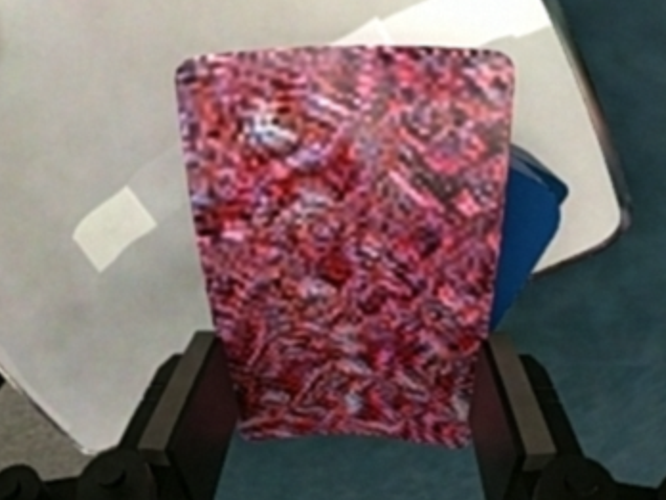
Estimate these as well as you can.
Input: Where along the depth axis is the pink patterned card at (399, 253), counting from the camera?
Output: 8.9cm
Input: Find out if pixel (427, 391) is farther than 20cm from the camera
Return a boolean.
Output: false
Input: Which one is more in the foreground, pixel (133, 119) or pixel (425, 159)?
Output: pixel (425, 159)
